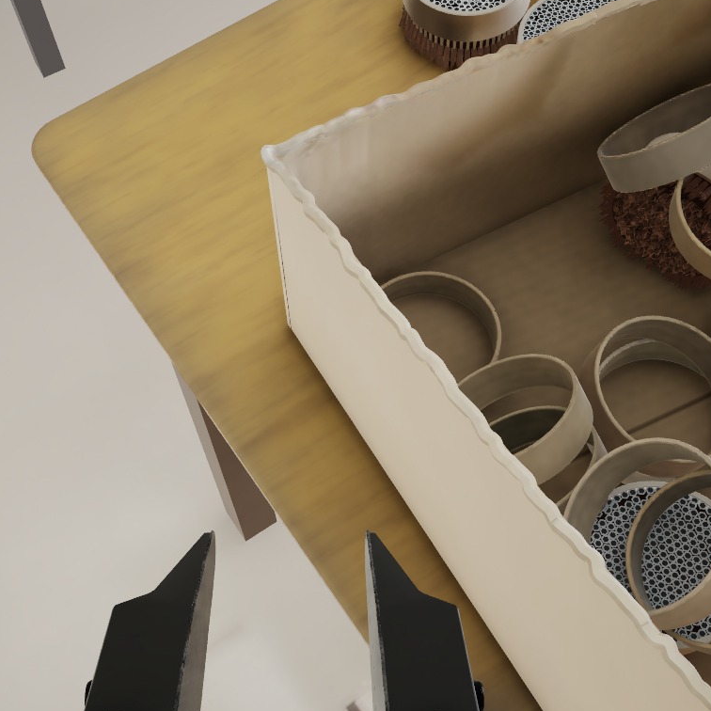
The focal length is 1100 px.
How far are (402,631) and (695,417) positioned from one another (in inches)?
21.62

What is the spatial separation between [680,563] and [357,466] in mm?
195

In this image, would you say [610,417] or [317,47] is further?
[317,47]

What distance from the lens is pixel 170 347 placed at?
70.9 centimetres

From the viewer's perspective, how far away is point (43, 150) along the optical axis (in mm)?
785

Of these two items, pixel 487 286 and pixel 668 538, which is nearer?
pixel 668 538

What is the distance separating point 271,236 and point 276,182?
6.97 inches

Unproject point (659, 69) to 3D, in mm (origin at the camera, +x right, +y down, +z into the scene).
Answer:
(180, -170, 668)

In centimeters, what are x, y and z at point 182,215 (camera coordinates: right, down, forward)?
(-11.9, -9.6, 75.7)

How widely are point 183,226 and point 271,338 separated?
0.11 meters

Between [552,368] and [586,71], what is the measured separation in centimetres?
16.8

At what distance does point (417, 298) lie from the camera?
2.350 feet

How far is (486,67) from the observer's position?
58.2cm

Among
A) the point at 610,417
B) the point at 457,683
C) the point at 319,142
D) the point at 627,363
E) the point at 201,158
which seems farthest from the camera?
the point at 201,158

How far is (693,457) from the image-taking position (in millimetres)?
552

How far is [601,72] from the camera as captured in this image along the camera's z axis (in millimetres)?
640

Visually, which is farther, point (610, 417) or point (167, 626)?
point (610, 417)

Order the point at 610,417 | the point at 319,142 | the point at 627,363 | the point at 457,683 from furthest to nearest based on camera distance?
the point at 627,363 > the point at 610,417 > the point at 319,142 > the point at 457,683

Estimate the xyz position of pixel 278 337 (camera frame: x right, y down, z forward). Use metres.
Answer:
(-0.050, -0.012, 0.711)

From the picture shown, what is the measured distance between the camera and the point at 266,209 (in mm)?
758

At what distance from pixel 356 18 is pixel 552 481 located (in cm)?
39.1

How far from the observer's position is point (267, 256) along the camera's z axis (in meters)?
0.74

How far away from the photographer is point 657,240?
70.0cm
